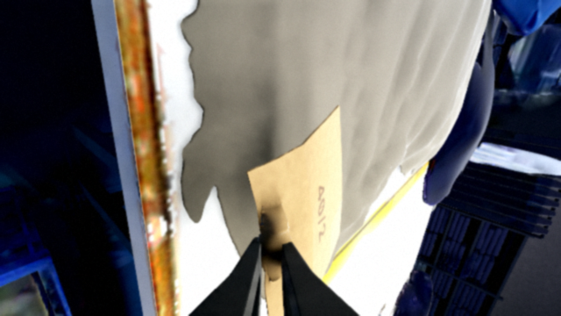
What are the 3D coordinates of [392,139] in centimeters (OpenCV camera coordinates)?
(14.0, -2.4, 30.7)

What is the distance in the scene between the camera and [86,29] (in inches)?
27.56

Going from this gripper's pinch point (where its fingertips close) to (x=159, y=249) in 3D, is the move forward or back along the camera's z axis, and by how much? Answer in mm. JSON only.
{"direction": "forward", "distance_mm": 43}

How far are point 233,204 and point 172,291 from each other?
0.237ft

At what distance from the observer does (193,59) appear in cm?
13.6

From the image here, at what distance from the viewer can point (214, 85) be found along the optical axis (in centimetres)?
15.0

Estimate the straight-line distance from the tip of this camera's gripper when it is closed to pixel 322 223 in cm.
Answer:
4.0

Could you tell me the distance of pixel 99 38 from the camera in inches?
4.94

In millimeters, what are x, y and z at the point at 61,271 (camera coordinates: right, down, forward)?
(-728, 378, 817)

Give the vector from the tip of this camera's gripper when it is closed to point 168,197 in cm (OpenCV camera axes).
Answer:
(-6.4, -1.7, 3.8)

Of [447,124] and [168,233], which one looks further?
[447,124]

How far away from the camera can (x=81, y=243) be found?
0.840 meters

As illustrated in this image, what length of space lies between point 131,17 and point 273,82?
90 mm

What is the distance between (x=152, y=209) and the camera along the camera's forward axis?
0.473 feet

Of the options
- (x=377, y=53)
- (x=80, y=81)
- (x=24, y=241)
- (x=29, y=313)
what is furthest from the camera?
(x=80, y=81)

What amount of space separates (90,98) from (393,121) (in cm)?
86.1

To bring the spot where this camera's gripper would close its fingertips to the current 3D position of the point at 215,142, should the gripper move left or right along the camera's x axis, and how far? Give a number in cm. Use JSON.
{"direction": "left", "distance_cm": 3.9}

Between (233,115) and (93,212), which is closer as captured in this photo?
(233,115)

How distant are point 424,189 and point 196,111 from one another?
1144 mm

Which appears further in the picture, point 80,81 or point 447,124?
point 80,81

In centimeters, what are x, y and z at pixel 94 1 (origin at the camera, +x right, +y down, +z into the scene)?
(-9.1, -7.6, 11.9)

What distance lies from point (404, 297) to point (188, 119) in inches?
76.73

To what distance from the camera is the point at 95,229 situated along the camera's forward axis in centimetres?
85.9

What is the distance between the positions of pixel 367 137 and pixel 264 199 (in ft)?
0.641

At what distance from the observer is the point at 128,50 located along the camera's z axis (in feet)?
0.374

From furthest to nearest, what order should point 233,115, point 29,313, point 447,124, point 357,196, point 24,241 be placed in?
1. point 29,313
2. point 24,241
3. point 447,124
4. point 357,196
5. point 233,115

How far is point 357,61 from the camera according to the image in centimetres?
22.1
